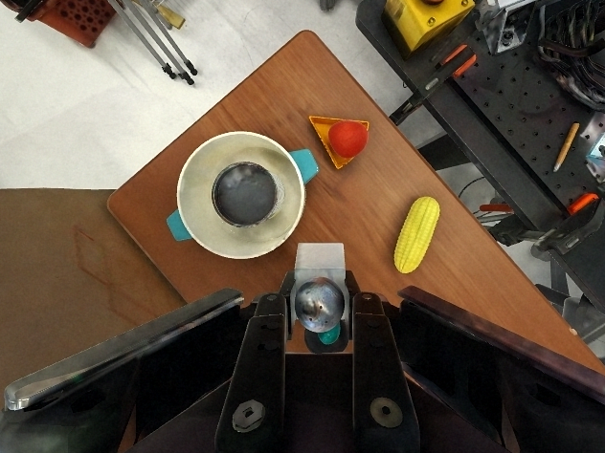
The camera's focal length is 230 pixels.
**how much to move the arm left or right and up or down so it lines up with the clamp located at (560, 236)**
0.303 metres to the right; 0.005 metres up

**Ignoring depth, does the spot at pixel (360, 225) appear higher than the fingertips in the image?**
yes

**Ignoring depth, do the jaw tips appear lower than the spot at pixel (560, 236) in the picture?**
yes

